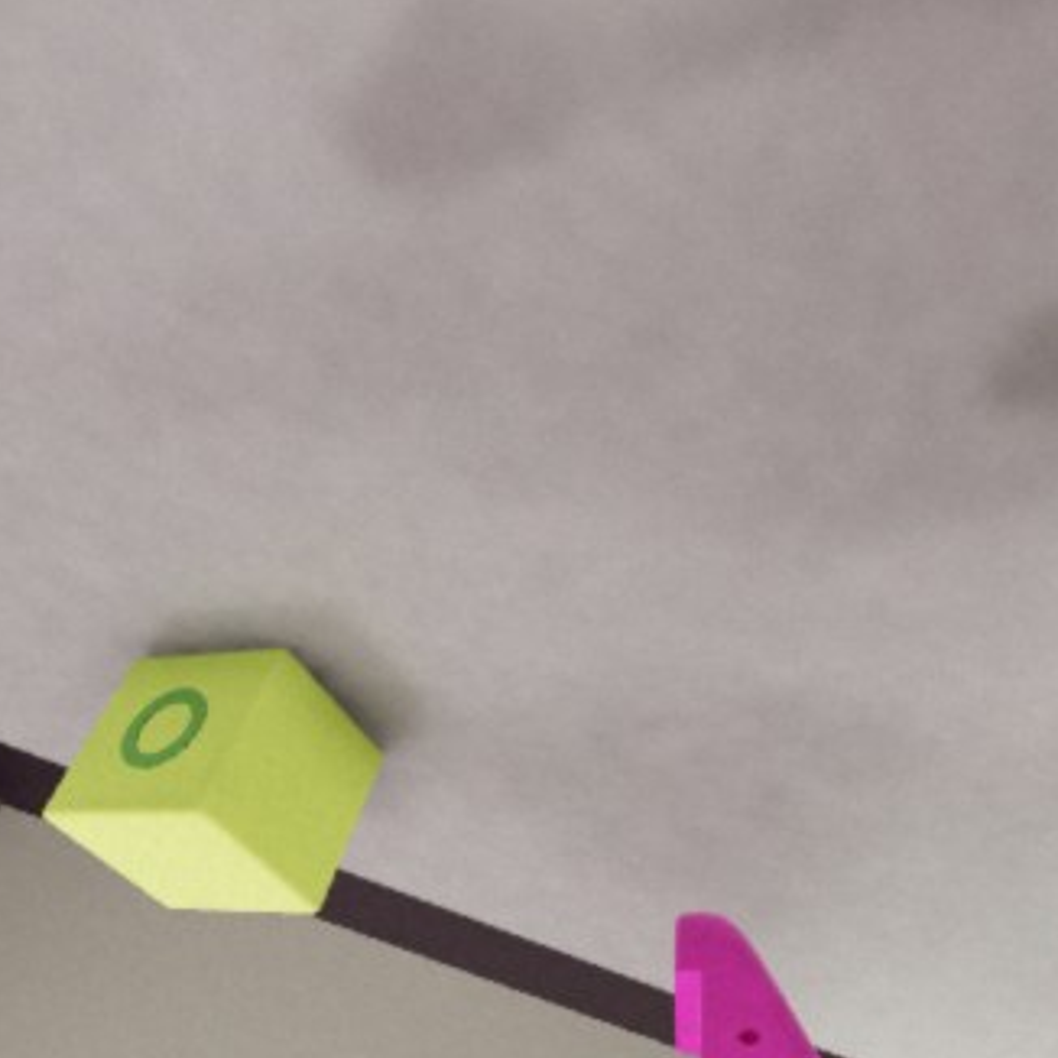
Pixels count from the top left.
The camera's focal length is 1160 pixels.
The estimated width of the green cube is 4cm.
